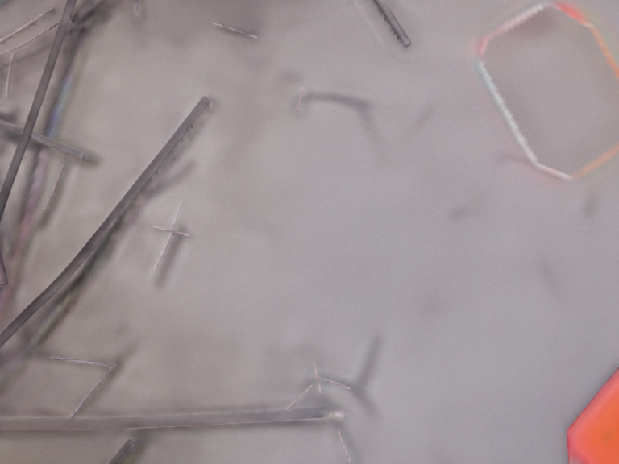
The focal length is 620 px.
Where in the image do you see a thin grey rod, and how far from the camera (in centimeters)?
(399, 29), 26.9 centimeters

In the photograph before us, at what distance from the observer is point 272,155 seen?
25.7 centimetres

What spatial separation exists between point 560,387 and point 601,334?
2.9 centimetres

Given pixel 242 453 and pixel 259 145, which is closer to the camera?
pixel 242 453

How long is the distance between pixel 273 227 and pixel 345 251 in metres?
0.031

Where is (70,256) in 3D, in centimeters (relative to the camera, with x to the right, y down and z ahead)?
(-9.2, 1.0, 24.2)

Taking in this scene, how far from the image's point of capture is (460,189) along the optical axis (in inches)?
10.32

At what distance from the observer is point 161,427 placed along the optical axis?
0.768 feet

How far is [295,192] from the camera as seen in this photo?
255 mm

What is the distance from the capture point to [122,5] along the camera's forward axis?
26.1 cm

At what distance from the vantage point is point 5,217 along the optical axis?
0.242 m

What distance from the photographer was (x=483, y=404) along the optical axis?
248 mm

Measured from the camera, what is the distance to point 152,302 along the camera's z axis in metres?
0.242

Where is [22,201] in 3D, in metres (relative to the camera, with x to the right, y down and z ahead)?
(-0.112, -0.012, 0.243)

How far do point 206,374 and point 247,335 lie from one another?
0.021 meters

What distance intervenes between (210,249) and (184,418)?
65 mm
